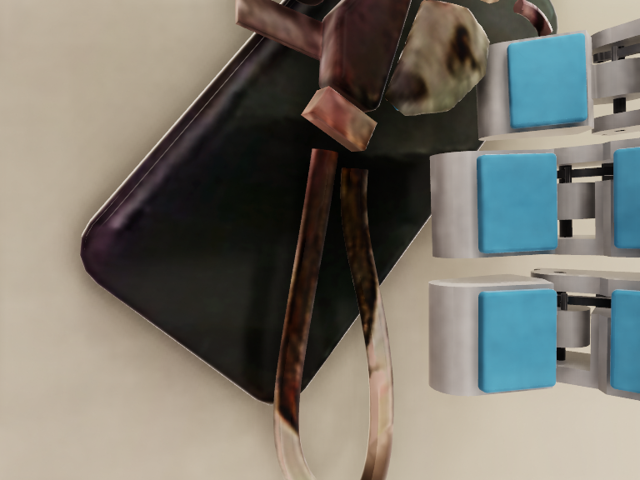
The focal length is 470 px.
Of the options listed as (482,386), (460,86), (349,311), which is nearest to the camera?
(482,386)

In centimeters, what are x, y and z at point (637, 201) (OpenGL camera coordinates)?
(6.8, 0.8, -10.2)

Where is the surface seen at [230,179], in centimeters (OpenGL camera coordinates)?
(-2.4, 1.6, -12.5)

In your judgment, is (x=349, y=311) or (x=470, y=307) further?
(x=349, y=311)

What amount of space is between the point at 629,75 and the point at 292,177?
0.092 m

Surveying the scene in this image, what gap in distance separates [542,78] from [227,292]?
0.328 ft

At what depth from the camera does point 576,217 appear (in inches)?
4.55

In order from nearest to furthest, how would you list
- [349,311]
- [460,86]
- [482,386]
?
[482,386] → [460,86] → [349,311]

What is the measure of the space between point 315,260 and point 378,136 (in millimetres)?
48

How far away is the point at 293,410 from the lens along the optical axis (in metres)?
0.121

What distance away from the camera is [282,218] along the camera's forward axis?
0.437 feet

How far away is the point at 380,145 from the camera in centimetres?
14.3

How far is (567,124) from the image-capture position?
12.4 centimetres

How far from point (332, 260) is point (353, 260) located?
18 millimetres

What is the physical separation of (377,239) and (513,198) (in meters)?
0.050

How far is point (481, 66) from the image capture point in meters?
0.126

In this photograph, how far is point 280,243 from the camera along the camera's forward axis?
5.27 inches

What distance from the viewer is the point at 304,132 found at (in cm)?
13.2

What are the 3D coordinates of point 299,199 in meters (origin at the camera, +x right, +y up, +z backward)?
(-0.006, 0.011, -0.135)

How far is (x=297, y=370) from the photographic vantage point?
120 mm

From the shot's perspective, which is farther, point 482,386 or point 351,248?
point 351,248

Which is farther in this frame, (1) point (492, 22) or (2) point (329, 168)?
(1) point (492, 22)

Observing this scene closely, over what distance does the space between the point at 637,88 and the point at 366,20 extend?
74mm
